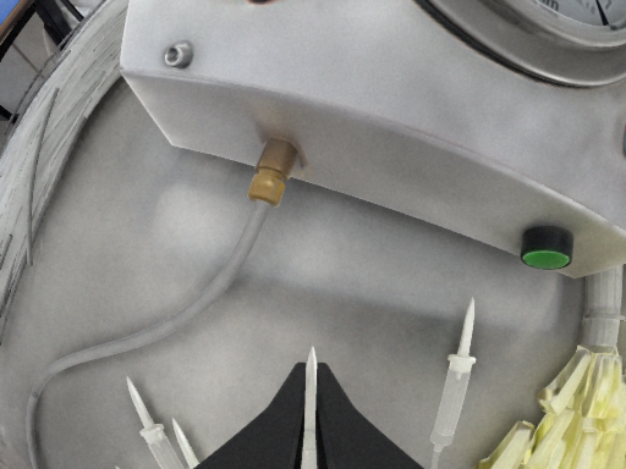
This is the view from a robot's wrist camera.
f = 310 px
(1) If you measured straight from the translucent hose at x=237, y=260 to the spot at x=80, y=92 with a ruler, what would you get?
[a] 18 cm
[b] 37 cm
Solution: [a]
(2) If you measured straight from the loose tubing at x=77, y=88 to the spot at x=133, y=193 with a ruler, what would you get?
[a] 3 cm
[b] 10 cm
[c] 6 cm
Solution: [b]
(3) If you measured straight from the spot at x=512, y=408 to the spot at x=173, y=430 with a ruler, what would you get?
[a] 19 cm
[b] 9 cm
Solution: [a]
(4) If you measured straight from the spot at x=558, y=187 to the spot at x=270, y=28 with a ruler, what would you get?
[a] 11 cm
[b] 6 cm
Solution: [a]
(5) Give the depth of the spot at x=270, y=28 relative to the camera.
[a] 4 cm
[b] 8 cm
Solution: [b]
